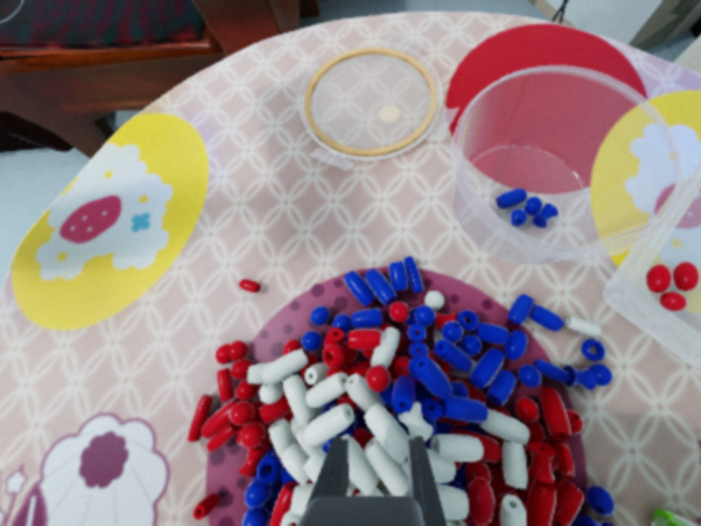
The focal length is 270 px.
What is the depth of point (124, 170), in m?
0.29
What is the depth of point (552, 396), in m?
0.20
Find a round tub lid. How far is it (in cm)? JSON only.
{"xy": [364, 96], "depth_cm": 29.8}
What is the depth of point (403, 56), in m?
0.30
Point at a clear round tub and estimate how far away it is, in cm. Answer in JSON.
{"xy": [612, 207], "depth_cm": 23.0}
